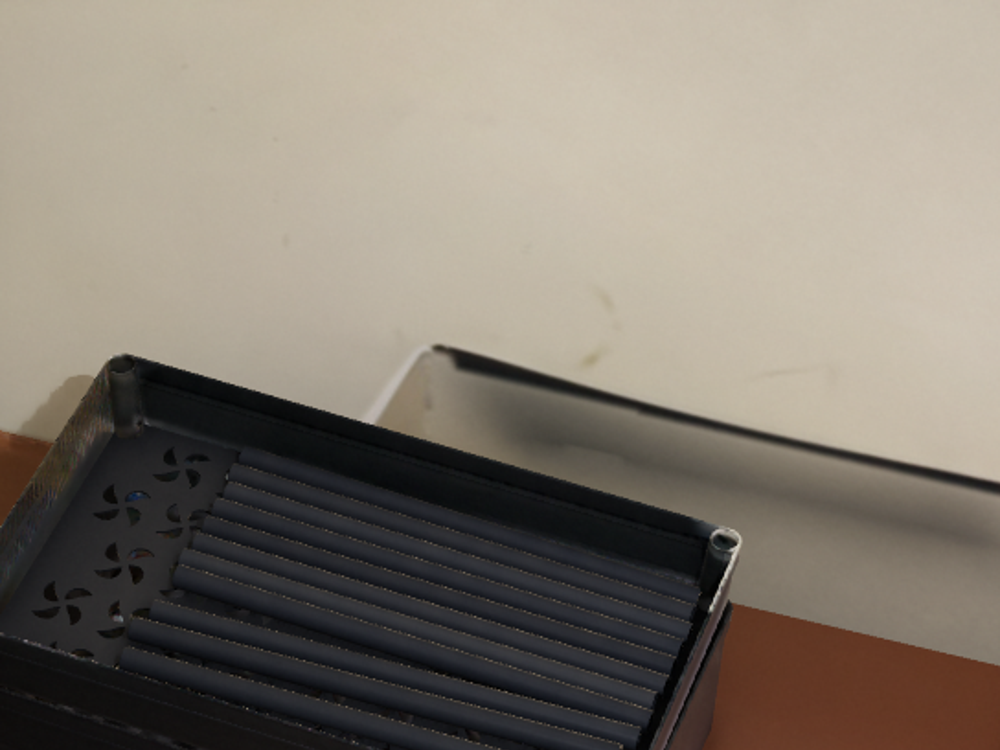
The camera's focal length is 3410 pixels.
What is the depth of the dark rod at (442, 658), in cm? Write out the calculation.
Actual size ≈ 25.8 cm
Edges: (173, 575), (652, 723)
Size in the image = √((652 − 173)² + (723 − 575)²) = 501 px
Depth = focal length × actual size / size in the image = 3410 × 25.8 / 501 = 175.6 cm
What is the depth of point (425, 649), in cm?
170.8
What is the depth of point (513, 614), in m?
1.73
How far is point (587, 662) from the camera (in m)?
1.71
